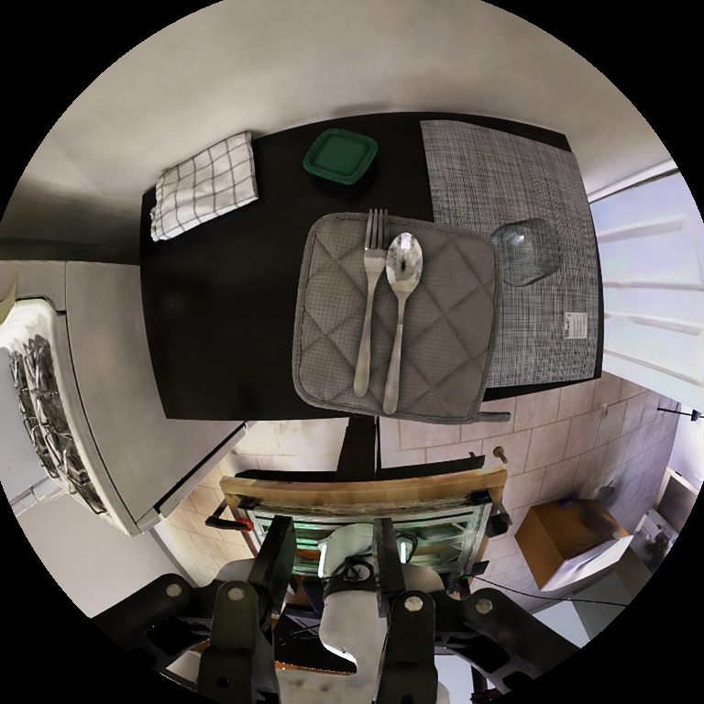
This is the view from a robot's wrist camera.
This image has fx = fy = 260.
Operator: By what amount is point (324, 122) deeper than the silver fork at (373, 257) in cm? Roughly is fine. Write numbers in words.
Robot: Seven centimetres
Operator: Depth to the silver spoon at (407, 258), please. (Unit: cm) Roughly is fine. Write numbers in words.
Robot: Twenty-three centimetres
Operator: I want to know how far the silver fork at (373, 257) is from point (390, 144). (Unit: cm) Roughly is fine. Write numbers in words.
Robot: Twenty-five centimetres
Operator: Is the clear stemless glass at (544, 250) out past 20 centimetres from the camera? Write 1 for yes and 0 for no.
Robot: 1
Operator: Could you tell me how far apart the white checked towel at (187, 199) and point (351, 597) really are in cm? Roughly is fine. Write numbers in words.
Robot: Sixty-nine centimetres
Operator: Give me the range from the camera to the white checked towel at (187, 199). (Unit: cm) Roughly is fine. Write numbers in words.
Robot: Thirty-three centimetres
Operator: What depth would a depth sensor at the camera report for point (236, 562) in cm? Roughly is fine. Write numbers in words.
Robot: Six centimetres
